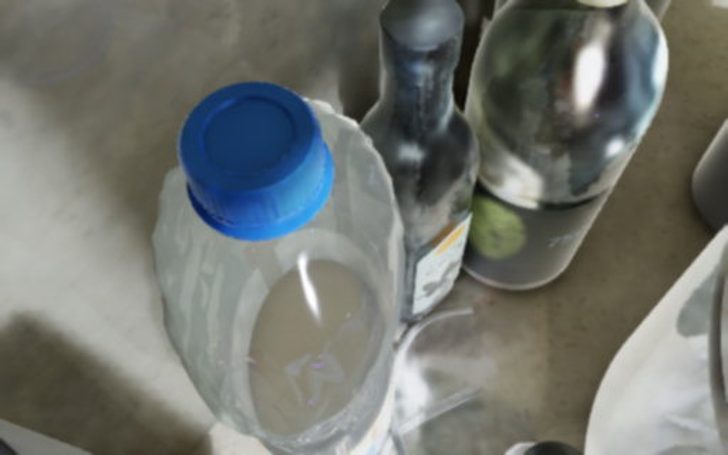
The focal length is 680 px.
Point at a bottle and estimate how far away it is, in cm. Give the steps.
Location: (265, 263)
Edge pixels: (153, 268), (405, 268)
Apparent size = 405 - 153 = 252 px
Actual size: about 8.1 cm
Depth = focal length * actual size / apparent size = 680 * 8.1 / 252 = 21.9 cm
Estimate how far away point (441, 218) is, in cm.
33.0
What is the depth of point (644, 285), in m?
0.455
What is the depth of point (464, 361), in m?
0.434
